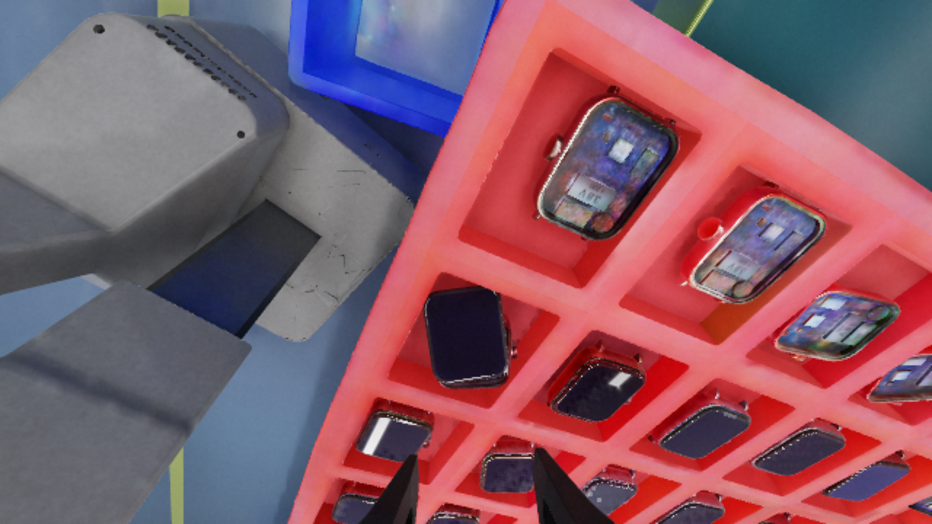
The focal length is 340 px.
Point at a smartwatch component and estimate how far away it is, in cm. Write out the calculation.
Position in the image: (460, 339)
Edges: (428, 345), (512, 332)
Apparent size = √((512 − 428)² + (345 − 332)²) = 85 px
True size ≈ 3.7 cm
Depth = focal length × true size / apparent size = 340 × 3.7 / 85 = 14.8 cm
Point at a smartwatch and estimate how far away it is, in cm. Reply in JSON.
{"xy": [597, 398], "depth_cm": 17.1}
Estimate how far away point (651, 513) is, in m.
0.230
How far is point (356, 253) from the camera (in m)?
0.730
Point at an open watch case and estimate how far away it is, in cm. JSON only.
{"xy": [832, 332], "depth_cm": 15.4}
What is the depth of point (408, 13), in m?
0.609
